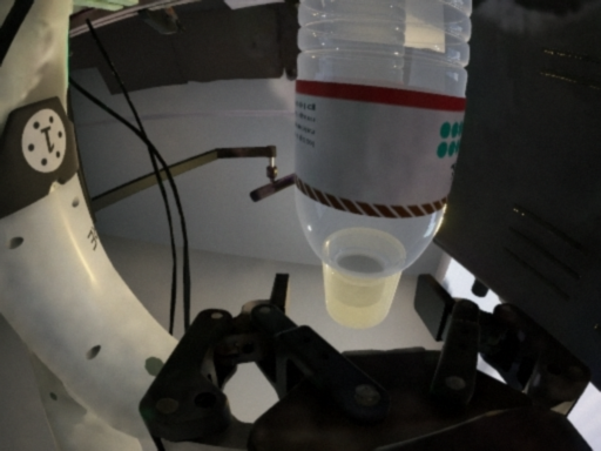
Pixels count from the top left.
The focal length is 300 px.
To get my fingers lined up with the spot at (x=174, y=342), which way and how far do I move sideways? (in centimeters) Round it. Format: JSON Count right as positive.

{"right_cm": -14}

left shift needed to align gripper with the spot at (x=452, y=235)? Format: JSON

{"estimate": false}

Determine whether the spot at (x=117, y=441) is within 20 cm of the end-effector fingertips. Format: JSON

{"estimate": false}

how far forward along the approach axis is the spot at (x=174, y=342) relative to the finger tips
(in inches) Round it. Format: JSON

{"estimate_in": 2}

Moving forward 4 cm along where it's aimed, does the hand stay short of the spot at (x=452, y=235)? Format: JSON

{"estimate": false}

